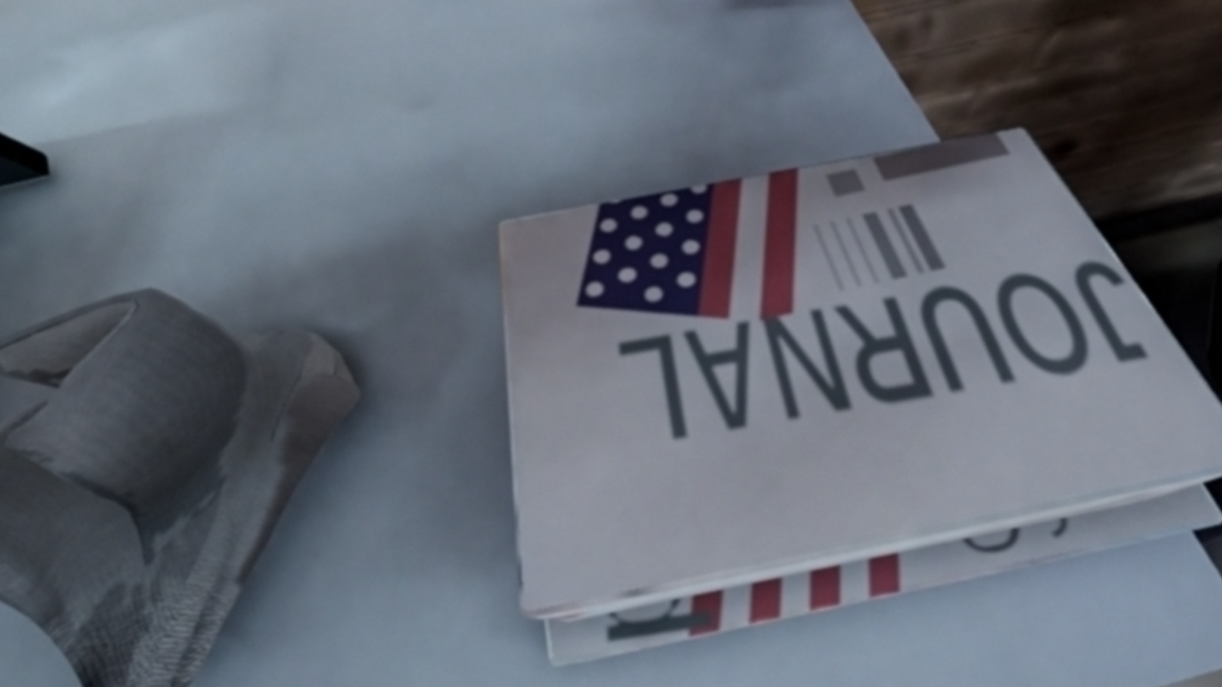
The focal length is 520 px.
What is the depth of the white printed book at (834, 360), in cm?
13.5
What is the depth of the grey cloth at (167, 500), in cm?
15.5
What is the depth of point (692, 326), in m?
0.140
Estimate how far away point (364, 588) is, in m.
0.184
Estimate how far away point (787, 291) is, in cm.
14.3
